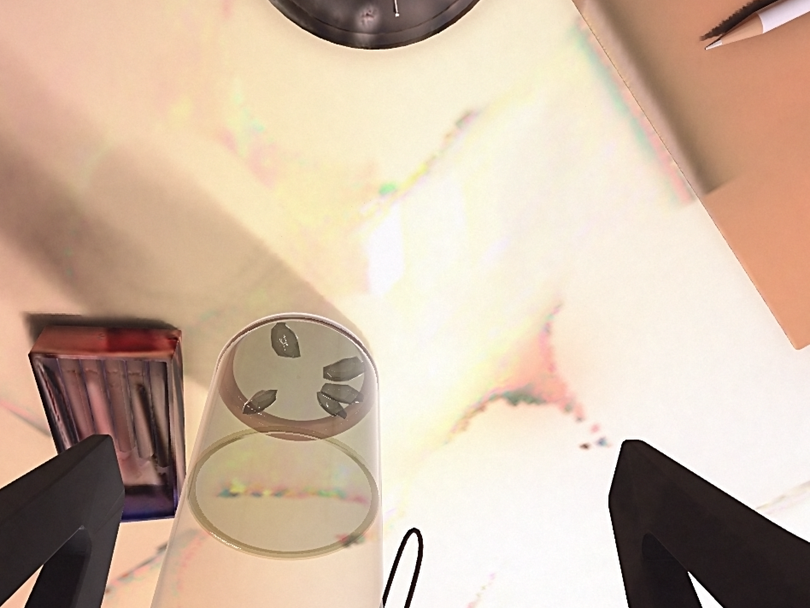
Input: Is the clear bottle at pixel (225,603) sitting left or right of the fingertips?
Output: Left.
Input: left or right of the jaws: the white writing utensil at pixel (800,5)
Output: Right.
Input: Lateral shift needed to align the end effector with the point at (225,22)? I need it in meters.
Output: Left 0.049 meters.
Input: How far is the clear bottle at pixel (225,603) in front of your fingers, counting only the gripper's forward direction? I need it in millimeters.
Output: 37 millimeters.
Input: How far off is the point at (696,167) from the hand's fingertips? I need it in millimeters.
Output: 212 millimeters.
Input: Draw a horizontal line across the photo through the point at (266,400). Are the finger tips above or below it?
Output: Below.
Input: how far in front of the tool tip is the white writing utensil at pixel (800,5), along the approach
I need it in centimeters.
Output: 16.1 centimeters.
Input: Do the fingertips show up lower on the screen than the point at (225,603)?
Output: No.
